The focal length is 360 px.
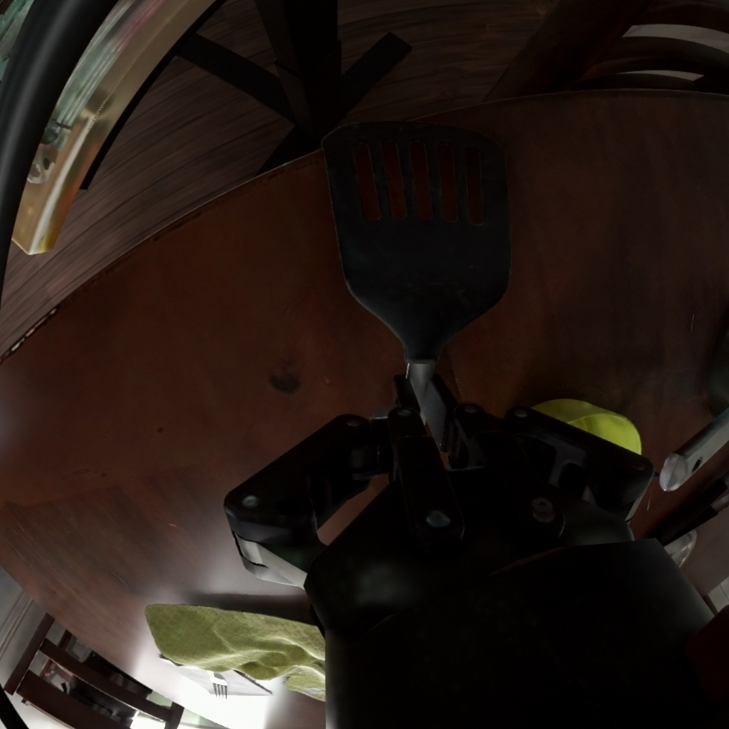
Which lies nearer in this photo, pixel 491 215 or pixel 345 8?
pixel 491 215

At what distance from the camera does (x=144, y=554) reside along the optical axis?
0.276 metres

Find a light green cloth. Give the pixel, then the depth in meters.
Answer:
(213, 640), 0.286 meters

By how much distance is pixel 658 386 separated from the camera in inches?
9.10

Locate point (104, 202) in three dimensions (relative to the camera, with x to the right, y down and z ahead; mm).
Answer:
(-767, -482, 800)

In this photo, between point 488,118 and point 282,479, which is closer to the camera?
point 282,479

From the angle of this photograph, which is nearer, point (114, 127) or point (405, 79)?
point (114, 127)

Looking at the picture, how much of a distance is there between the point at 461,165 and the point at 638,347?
194 millimetres

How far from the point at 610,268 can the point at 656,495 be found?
0.875 feet

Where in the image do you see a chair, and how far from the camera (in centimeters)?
[123, 695], 45.1 centimeters

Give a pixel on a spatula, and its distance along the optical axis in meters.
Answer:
(408,288), 0.131 meters

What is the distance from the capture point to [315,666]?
33.0 cm

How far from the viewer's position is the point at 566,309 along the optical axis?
0.676 feet

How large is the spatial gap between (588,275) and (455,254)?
5.09 inches

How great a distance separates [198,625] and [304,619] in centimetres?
11.8

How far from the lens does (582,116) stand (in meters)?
0.160

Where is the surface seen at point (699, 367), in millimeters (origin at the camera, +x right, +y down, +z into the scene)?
(303, 1, 227)

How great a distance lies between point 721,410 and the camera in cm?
21.0

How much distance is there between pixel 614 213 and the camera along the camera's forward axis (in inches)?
7.21

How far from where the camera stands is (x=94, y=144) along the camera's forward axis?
0.502 feet
